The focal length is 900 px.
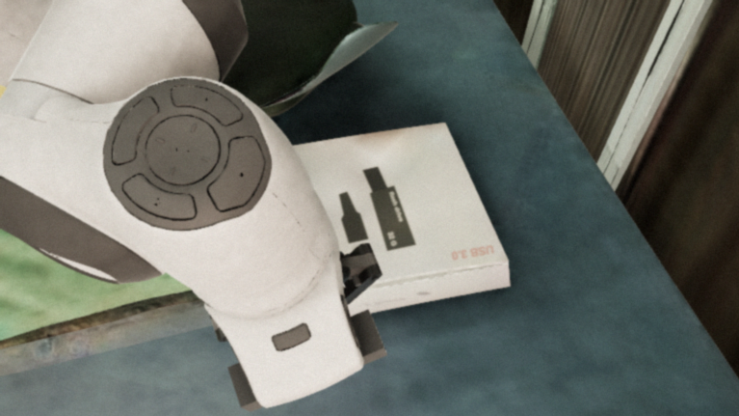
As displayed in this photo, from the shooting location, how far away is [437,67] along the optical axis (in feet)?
3.14

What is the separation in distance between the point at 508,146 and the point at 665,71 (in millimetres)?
166

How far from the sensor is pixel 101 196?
1.274ft

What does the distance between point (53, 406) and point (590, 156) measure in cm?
53.7

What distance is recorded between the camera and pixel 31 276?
773 mm

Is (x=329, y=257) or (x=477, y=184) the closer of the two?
(x=329, y=257)

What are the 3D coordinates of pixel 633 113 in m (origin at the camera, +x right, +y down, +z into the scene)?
(0.279, -0.100, 0.949)

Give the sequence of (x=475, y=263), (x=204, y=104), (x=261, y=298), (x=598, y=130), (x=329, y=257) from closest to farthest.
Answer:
(x=204, y=104) → (x=261, y=298) → (x=329, y=257) → (x=475, y=263) → (x=598, y=130)

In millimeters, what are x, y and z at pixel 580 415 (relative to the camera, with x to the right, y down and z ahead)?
(166, 163, 706)

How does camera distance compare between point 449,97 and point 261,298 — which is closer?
point 261,298

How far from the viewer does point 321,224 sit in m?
0.49

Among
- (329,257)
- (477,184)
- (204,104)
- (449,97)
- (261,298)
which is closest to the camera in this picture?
(204,104)

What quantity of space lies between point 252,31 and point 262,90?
55mm

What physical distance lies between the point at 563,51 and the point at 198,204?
3.473 ft

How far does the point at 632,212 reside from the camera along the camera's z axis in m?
1.02

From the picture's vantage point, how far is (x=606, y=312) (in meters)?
0.77

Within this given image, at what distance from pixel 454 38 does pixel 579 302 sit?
1.160 ft

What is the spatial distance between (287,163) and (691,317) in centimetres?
48.7

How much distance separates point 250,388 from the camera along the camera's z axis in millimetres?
524

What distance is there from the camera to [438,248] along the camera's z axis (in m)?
0.75

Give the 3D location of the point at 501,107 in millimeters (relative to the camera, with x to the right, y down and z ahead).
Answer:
(135, -103, 920)

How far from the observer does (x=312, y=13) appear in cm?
87.5
